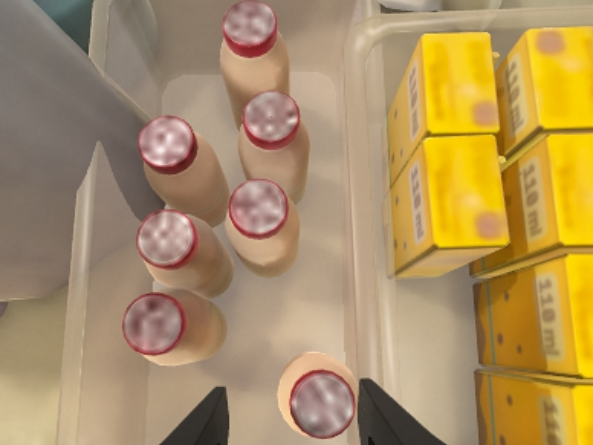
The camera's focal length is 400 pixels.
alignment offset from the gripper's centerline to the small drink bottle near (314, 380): right by 0.010 m; down by 0.025 m
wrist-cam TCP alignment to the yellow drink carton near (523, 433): right by 0.106 m; down by 0.063 m
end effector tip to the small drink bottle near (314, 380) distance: 0.046 m
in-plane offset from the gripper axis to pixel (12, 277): left by 0.144 m; down by 0.011 m
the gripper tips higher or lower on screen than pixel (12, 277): lower
